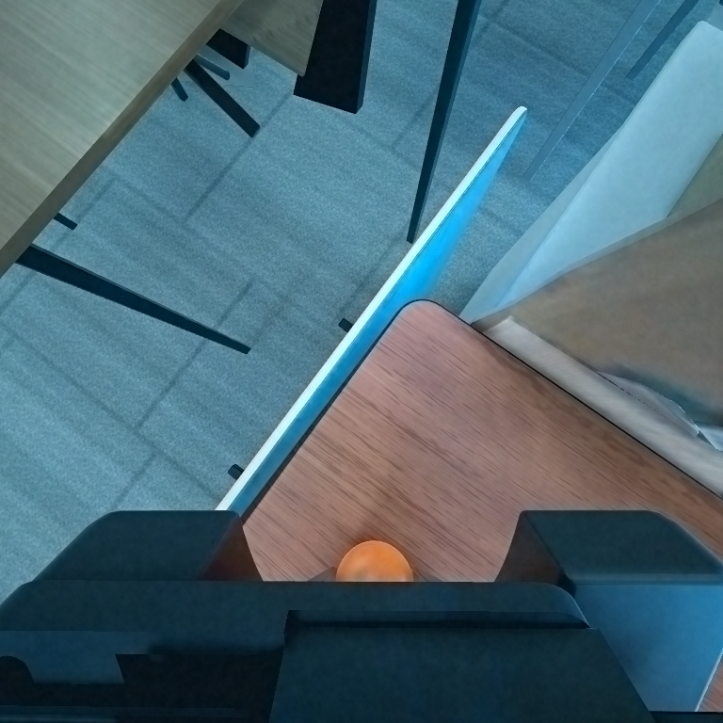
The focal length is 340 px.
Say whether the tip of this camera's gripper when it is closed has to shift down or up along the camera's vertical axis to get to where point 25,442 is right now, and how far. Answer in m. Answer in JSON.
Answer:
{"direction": "down", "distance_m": 0.119}

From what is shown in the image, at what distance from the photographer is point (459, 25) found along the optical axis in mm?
388

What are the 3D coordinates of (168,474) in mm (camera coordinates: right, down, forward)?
(-480, 281, 853)

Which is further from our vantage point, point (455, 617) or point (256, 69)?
point (256, 69)

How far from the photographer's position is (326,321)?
890 mm

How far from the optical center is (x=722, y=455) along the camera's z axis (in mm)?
128

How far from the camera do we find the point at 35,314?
0.913m

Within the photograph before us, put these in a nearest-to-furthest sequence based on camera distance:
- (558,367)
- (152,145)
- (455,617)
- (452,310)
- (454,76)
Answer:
(455,617) → (558,367) → (454,76) → (452,310) → (152,145)

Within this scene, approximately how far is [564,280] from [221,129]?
1.159 m

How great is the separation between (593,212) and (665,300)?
265mm

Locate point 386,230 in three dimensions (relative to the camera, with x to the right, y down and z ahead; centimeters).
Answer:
(6.6, -35.0, 91.6)

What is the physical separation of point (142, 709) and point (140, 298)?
52.3 centimetres

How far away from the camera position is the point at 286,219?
3.042 ft

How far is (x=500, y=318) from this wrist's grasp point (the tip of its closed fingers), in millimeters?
121

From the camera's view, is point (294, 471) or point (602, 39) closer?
point (294, 471)

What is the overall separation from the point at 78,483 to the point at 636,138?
3.950ft

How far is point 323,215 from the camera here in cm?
92.6

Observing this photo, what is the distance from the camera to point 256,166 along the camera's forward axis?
94.9 centimetres

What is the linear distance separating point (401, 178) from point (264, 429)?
0.758 meters

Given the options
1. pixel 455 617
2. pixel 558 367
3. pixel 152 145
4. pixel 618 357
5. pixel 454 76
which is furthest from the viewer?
pixel 152 145

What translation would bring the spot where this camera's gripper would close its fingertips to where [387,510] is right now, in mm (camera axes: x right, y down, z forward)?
(8, -18, 20)

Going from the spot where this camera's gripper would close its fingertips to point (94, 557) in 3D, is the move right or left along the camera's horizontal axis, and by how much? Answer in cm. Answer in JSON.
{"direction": "left", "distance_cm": 3.5}

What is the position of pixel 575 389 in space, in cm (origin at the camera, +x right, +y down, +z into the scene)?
(10.0, 1.3, 16.0)

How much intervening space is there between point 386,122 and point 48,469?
1268mm

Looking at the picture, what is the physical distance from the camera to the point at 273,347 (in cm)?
88.5

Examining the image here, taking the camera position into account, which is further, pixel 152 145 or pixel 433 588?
pixel 152 145

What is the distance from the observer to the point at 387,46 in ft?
3.227
